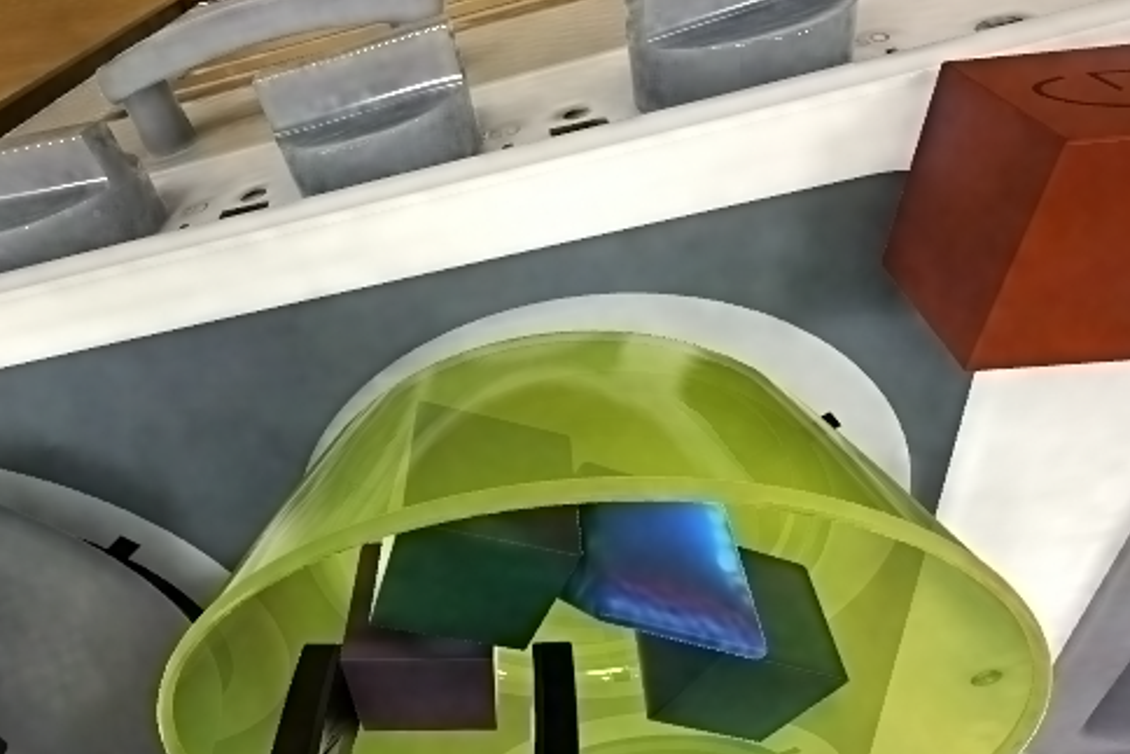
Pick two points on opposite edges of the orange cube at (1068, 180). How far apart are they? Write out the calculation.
Physical size ≈ 3.4 cm
Edge pixels: (1060, 51), (1081, 363)
Size in the image = sqrt((1081 - 1060)^2 + (363 - 51)^2) = 313 px
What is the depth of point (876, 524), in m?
0.06
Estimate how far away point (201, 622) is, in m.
0.07
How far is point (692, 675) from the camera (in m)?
0.12
